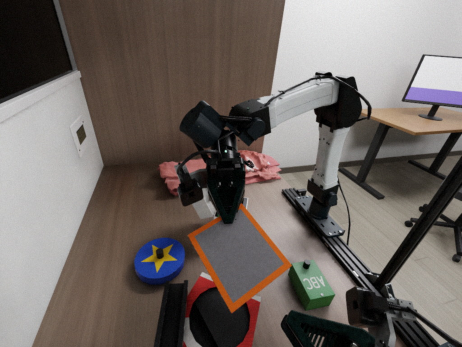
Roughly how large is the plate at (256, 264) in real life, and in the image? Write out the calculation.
True size ≈ 12.4 cm
Edge pixels: (208, 222), (261, 289)
Size in pixels = √((261 − 208)² + (289 − 222)²) = 85 px
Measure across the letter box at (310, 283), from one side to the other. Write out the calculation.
True size ≈ 8.0 cm
Edge pixels: (296, 291), (324, 277)
Size in pixels = √((324 − 296)² + (291 − 277)²) = 31 px
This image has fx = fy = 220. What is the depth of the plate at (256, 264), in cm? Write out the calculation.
Distance from the camera = focal length × true size / size in pixels = 220 × 12.4 / 85 = 32.1 cm
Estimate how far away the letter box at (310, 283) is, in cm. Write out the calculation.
Distance from the camera = focal length × true size / size in pixels = 220 × 8.0 / 31 = 56.8 cm
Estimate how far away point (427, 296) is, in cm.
137.0
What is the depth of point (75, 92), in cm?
77.1
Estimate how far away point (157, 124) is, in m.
0.99
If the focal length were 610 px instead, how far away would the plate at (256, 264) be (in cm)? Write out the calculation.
Distance from the camera = focal length × true size / size in pixels = 610 × 12.4 / 85 = 89.0 cm
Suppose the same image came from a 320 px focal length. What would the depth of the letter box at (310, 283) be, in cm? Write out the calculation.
Distance from the camera = focal length × true size / size in pixels = 320 × 8.0 / 31 = 82.6 cm
